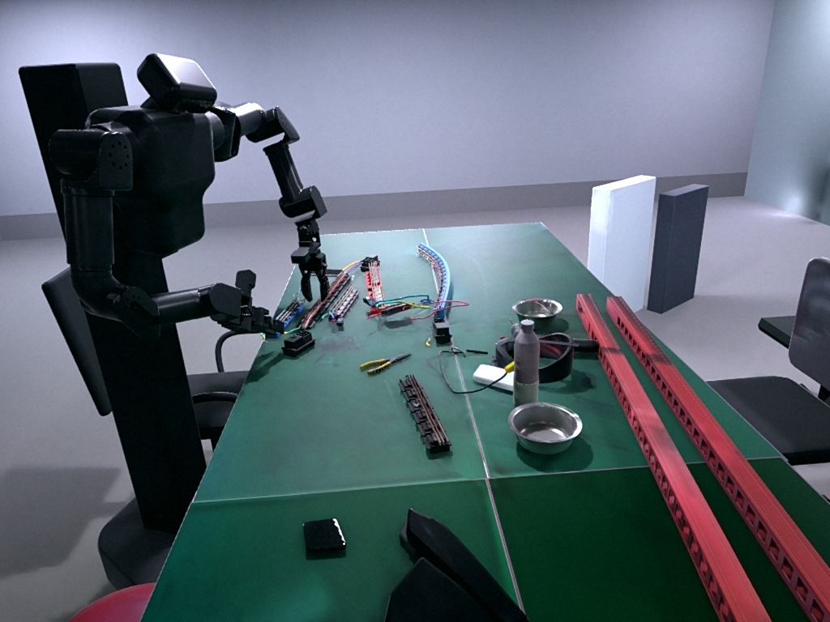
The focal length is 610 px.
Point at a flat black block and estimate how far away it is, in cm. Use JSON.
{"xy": [333, 538], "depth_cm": 107.3}
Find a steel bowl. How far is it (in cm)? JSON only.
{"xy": [532, 428], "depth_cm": 138.7}
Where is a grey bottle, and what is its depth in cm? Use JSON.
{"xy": [522, 351], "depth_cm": 140.6}
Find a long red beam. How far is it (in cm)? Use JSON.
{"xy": [669, 477], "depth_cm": 112.7}
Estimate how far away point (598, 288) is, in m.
2.211
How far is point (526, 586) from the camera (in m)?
0.976
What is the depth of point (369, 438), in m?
1.391
